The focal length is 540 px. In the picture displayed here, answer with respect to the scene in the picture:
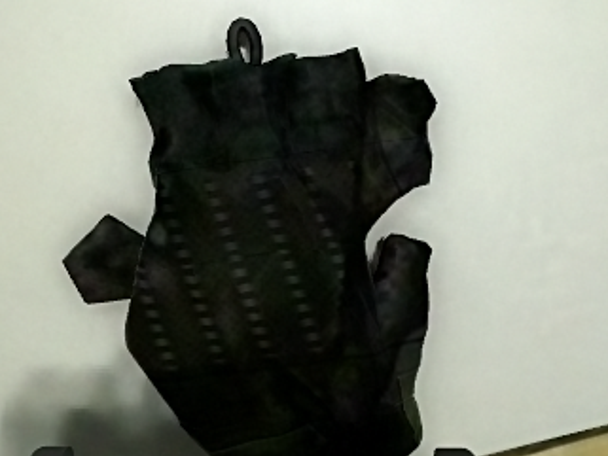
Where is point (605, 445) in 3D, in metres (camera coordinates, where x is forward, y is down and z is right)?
(0.411, 0.161, 0.220)

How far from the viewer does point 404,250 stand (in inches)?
7.86

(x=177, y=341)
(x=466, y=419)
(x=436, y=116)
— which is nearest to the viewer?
(x=177, y=341)

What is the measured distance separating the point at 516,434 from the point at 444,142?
5.23 inches

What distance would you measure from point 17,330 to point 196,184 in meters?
0.104

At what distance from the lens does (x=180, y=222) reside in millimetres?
186

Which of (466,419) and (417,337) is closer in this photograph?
(417,337)

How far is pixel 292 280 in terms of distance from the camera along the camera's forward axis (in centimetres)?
19.2

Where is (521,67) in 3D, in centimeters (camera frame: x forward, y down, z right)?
(20.8, -5.9, 8.0)

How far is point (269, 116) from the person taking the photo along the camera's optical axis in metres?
0.186

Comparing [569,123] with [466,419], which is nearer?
[569,123]

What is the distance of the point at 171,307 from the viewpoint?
0.616 feet

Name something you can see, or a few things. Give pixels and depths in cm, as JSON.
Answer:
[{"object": "black glove", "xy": [239, 233], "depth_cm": 18.9}]

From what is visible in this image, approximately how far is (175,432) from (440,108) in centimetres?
17.3

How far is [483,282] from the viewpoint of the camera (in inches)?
8.88

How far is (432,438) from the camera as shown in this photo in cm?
24.0

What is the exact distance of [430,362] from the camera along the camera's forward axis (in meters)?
0.231

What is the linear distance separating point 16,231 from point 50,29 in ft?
0.256
